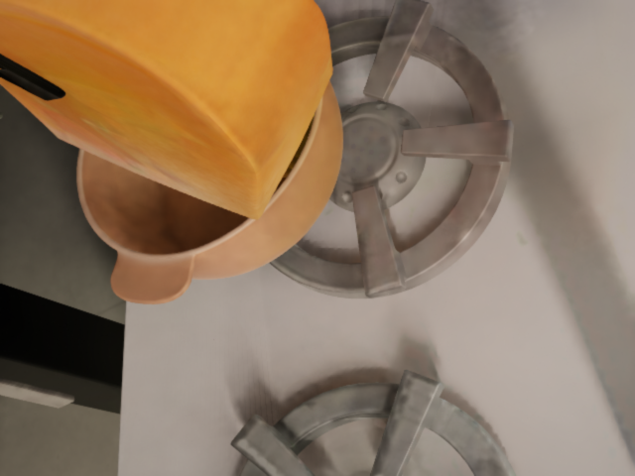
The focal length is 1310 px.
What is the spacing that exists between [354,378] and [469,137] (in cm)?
11.6

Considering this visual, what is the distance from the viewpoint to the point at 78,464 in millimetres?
1638

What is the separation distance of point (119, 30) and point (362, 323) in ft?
0.827

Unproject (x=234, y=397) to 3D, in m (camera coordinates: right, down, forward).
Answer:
(-0.037, 0.072, 0.591)

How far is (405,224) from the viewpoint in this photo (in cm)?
58.2

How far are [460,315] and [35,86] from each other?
225 mm

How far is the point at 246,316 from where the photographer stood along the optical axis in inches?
23.59

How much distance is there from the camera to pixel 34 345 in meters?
1.196

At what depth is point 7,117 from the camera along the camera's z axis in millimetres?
1822

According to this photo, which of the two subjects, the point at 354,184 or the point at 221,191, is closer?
the point at 221,191

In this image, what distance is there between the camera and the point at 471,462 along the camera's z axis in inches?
20.90

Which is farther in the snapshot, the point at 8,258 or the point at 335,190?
the point at 8,258

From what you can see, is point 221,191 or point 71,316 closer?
point 221,191

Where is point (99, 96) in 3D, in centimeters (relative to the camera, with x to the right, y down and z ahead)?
(-6.7, -4.4, 40.4)

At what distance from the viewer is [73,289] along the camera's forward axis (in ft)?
5.601

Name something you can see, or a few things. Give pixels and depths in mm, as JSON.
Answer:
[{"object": "play kitchen", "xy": [391, 175], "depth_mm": 580}]

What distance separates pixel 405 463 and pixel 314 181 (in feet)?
0.395

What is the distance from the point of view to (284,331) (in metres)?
0.590
